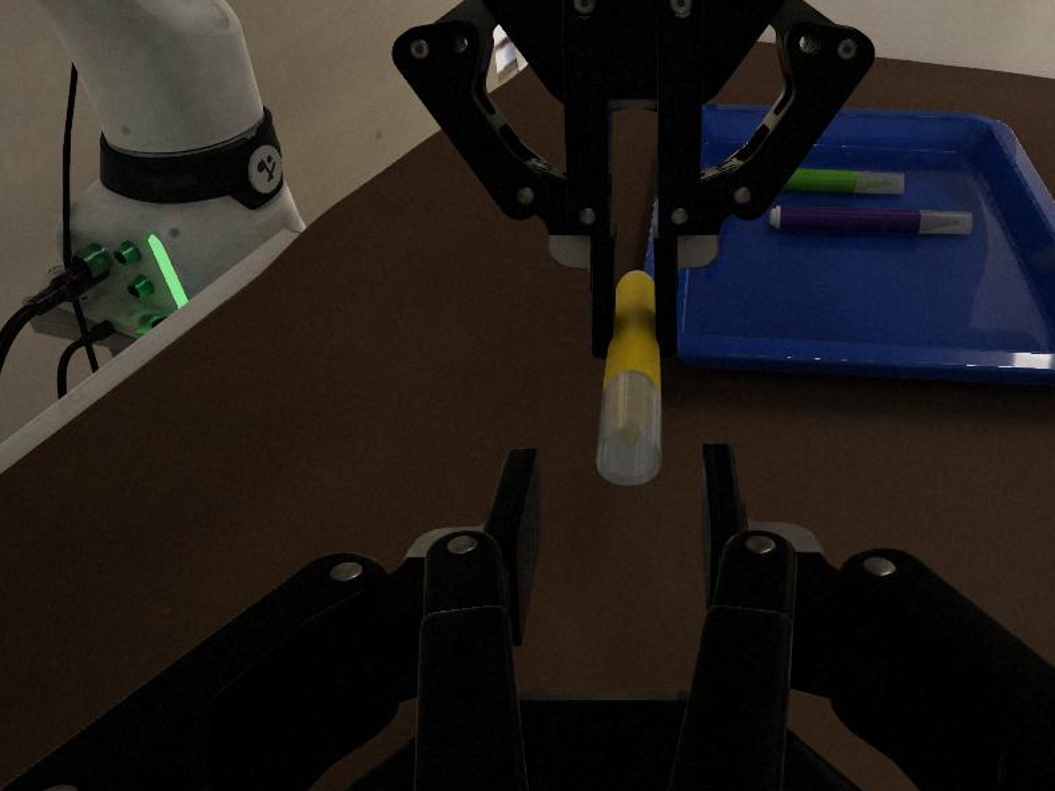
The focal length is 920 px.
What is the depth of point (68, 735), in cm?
34.1
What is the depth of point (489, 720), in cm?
10.5
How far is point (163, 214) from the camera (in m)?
0.666
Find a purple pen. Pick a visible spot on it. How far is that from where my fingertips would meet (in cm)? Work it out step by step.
Where the fingertips would meet: at (619, 484), depth ≈ 19.4 cm
Purple pen: at (837, 221), depth ≈ 62.1 cm
Ahead = object depth - fingertip depth = 62.1 - 19.4 = 42.7 cm
Right of the fingertips ≈ 13.6 cm
Down from the fingertips ≈ -9.4 cm
Distance = sqrt(ahead^2 + right^2 + down^2) = sqrt(42.7^2 + 13.6^2 + (-9.4)^2) = 45.8 cm
